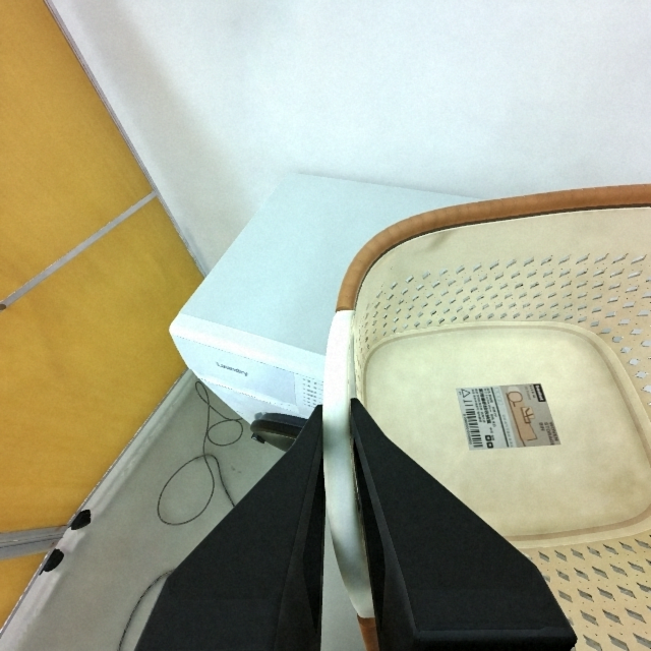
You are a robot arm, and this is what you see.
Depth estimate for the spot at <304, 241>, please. Roughly 47.0cm from the viewpoint.
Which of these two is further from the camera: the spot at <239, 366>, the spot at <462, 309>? The spot at <239, 366> is the more distant one.
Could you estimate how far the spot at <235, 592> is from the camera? It's roughly 3.8cm from the lens.
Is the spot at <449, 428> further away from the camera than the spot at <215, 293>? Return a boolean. False
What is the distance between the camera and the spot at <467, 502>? Looks like 21.8cm.
